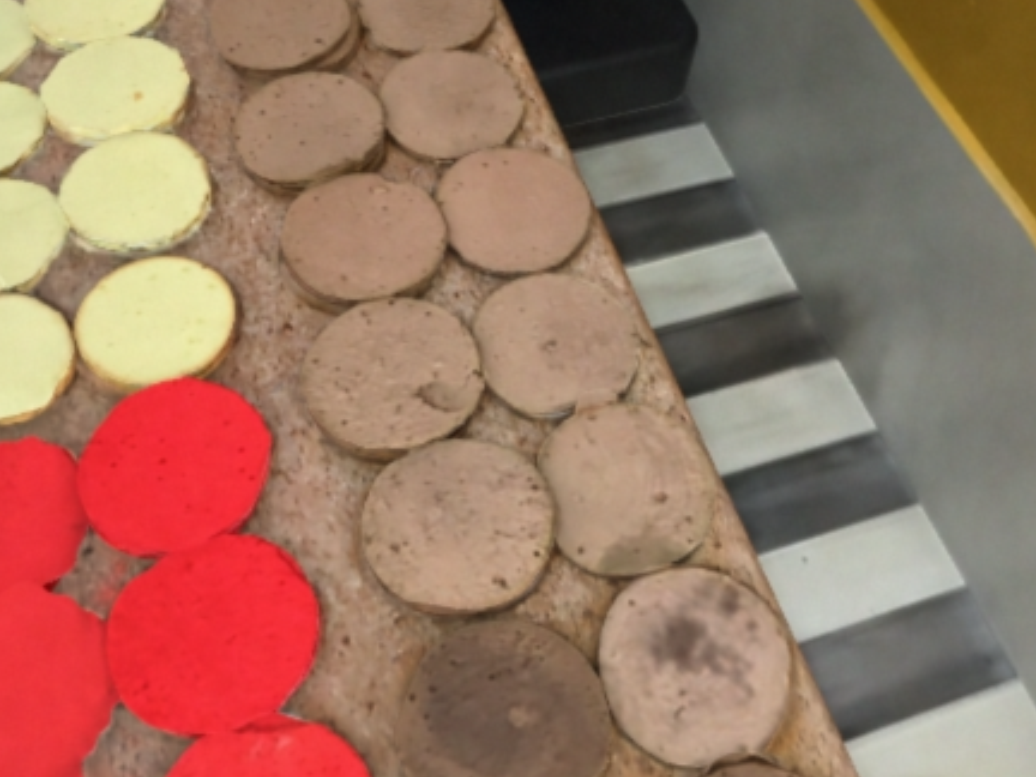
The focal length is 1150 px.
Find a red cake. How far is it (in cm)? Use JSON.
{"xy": [214, 675], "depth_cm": 88.5}
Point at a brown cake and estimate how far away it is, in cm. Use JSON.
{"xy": [523, 718], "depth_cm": 87.6}
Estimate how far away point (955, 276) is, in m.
1.67
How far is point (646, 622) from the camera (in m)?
0.94
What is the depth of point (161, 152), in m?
1.19
